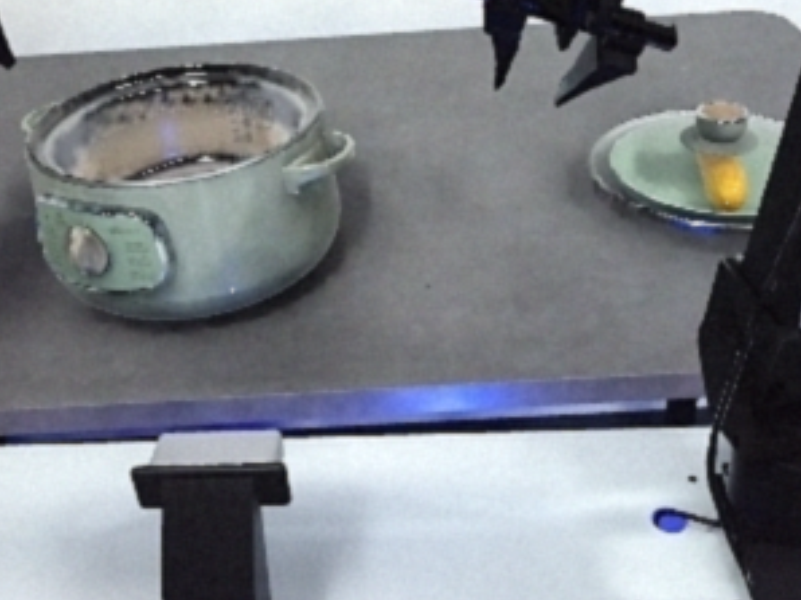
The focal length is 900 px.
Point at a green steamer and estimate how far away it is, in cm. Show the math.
Position in the image: (229, 170)
Opposite edges: (35, 216), (346, 166)
Size in the image = √((346 − 35)² + (216 − 166)²) = 315 px
Actual size ≈ 23.4 cm
Depth = focal length × actual size ÷ size in the image = 900 × 23.4 ÷ 315 = 66.9 cm
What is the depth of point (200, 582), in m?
0.402
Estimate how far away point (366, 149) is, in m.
0.969
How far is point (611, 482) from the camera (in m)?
0.540
